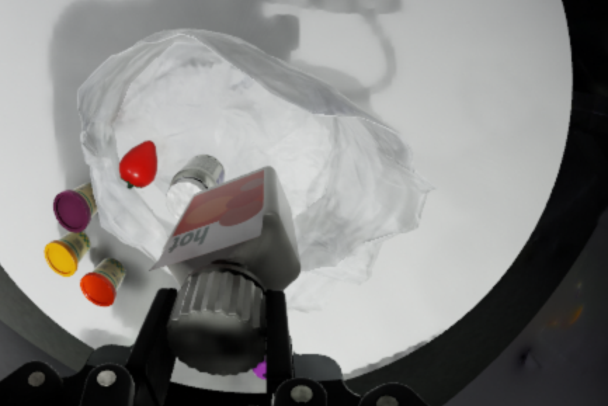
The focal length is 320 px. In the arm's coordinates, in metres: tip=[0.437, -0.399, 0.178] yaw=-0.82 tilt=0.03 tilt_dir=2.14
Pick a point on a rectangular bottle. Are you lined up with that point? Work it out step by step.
Rectangular bottle: pixel (261, 238)
Where the gripper would land: (243, 206)
Offset right in the picture: about 0.013 m
Offset up in the picture: about 0.020 m, ignoring height (the point only appears below the landing spot because of the viewpoint)
Picture right, in the arm's axes = (cos(yaw), sin(yaw)) = (cos(-0.82), sin(-0.82)) = (0.682, -0.731)
Picture up, in the arm's axes = (-sin(yaw), cos(yaw)) = (0.731, 0.682)
Move = offset right * picture right + offset up * picture up = 0.013 * (0.682, -0.731) + 0.020 * (0.731, 0.682) = (0.023, 0.004) m
New position = tip + move = (0.437, -0.399) + (0.023, 0.004) = (0.460, -0.395) m
Length of the move = sqrt(0.023^2 + 0.004^2) = 0.023 m
Lined up (within 0.02 m)? 0.023 >= 0.02, so no
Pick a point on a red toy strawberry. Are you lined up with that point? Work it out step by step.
Red toy strawberry: pixel (136, 159)
Where the gripper would land: (243, 206)
Offset right in the picture: about -0.122 m
Offset up in the picture: about 0.000 m
Picture right, in the arm's axes = (cos(yaw), sin(yaw)) = (cos(-0.82), sin(-0.82)) = (0.682, -0.731)
Picture up, in the arm's axes = (-sin(yaw), cos(yaw)) = (0.731, 0.682)
Move = offset right * picture right + offset up * picture up = -0.122 * (0.682, -0.731) + 0.000 * (0.731, 0.682) = (-0.083, 0.089) m
New position = tip + move = (0.437, -0.399) + (-0.083, 0.089) = (0.354, -0.310) m
Length of the move = sqrt((-0.083)^2 + 0.089^2) = 0.122 m
Lined up (within 0.02 m)? 0.122 >= 0.02, so no
